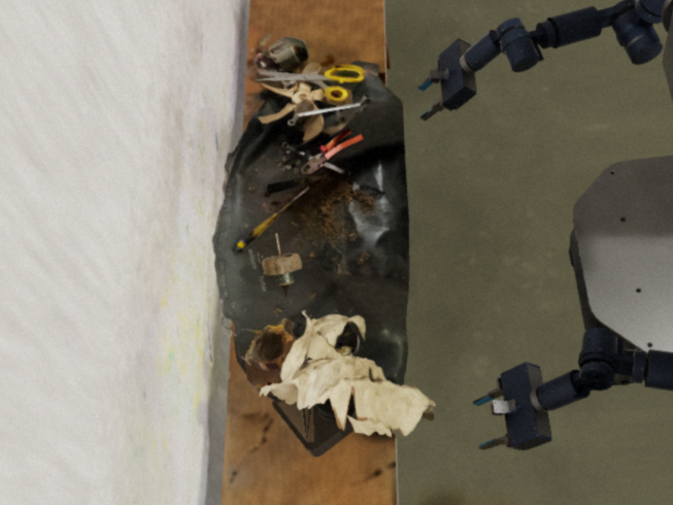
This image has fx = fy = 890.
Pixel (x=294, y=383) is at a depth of 1.83 meters.
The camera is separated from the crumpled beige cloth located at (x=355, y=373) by 1.85 meters.
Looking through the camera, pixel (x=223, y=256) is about 2.18 meters away.
